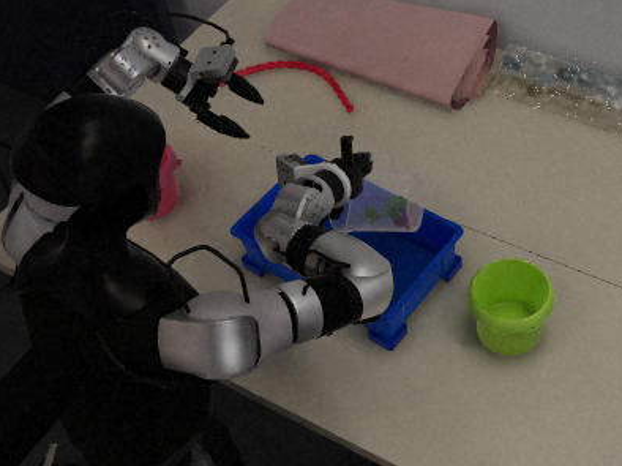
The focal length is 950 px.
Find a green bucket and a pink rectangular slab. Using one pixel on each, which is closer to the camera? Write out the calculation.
Green bucket: pixel (521, 305), depth ≈ 139.0 cm
Pink rectangular slab: pixel (367, 32), depth ≈ 175.3 cm
Comparison: 139.0 < 175.3
Closer to the camera: green bucket
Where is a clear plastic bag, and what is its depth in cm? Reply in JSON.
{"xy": [583, 84], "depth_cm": 165.2}
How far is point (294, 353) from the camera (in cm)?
136.5
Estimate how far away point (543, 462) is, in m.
1.232
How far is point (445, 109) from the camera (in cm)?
167.3
